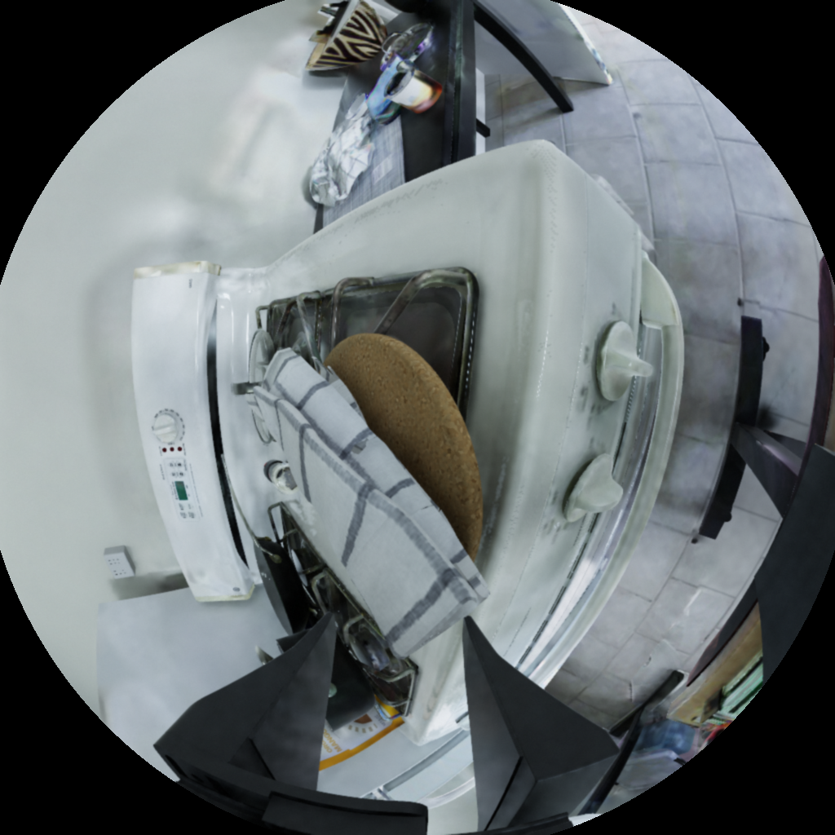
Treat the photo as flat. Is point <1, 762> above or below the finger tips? Below
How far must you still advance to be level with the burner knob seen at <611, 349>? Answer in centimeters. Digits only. 2.8
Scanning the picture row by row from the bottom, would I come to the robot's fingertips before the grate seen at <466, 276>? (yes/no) Yes
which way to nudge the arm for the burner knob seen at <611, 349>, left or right right
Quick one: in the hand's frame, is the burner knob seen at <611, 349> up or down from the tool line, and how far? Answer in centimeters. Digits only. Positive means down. -12.5
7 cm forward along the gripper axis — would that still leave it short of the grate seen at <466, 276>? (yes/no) No
